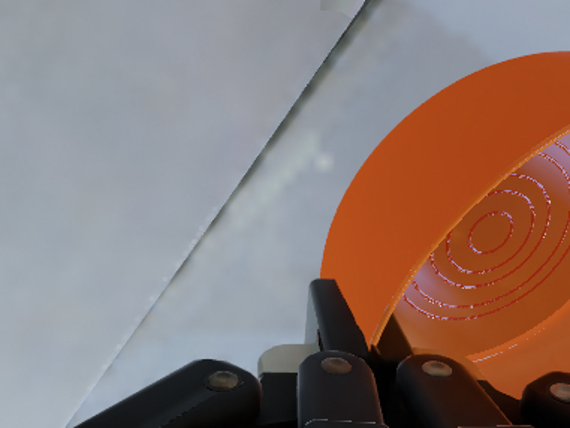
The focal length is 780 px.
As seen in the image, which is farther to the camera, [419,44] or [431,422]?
[419,44]

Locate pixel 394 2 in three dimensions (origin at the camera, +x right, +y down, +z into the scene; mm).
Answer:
(26, -50, 186)

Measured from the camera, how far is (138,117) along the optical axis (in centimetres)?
18.1

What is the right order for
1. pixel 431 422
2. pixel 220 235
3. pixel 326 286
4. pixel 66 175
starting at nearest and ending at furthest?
pixel 431 422
pixel 326 286
pixel 66 175
pixel 220 235

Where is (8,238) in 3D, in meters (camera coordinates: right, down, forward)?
(-0.068, 0.006, 0.186)

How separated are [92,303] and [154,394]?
95 mm

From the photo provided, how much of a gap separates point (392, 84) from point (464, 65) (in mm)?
19

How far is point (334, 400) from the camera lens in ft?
0.38

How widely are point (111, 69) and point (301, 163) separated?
5.5 cm

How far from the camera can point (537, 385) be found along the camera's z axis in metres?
0.12

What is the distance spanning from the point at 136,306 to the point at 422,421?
0.11m

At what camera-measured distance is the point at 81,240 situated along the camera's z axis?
0.19 meters

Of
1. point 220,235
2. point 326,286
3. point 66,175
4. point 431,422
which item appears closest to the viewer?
point 431,422

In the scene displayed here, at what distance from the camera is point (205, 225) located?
202 millimetres

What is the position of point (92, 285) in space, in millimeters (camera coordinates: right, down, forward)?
(-50, 19, 200)

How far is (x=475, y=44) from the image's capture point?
0.20 meters

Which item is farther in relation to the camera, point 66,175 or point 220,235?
point 220,235

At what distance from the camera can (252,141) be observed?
193mm

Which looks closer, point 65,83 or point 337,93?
point 65,83

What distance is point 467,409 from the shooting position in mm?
115

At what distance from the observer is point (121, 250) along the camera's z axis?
0.647 ft

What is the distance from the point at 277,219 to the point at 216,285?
25mm

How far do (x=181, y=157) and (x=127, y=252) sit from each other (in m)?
0.03
